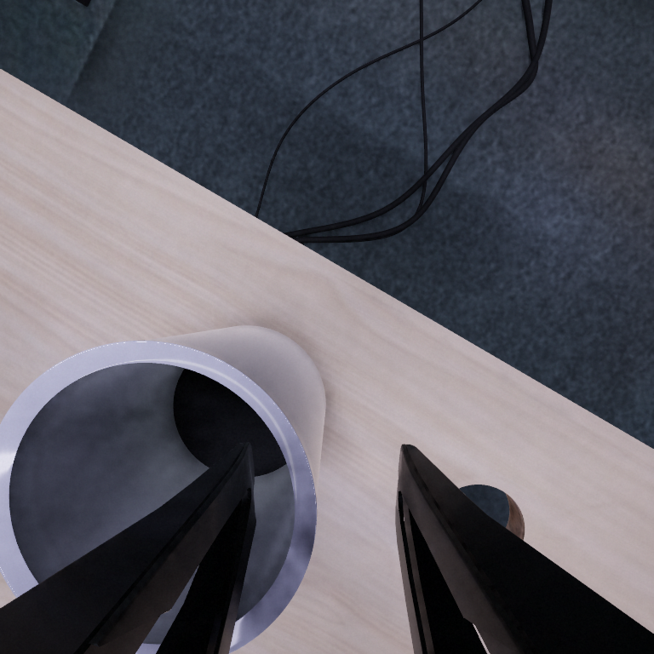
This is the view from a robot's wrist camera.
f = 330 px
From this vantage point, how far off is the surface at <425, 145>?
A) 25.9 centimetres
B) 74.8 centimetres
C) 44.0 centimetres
B
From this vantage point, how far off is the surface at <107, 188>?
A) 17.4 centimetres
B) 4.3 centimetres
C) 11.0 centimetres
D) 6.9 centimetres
A
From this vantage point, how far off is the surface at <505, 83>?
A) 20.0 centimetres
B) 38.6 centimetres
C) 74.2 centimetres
C
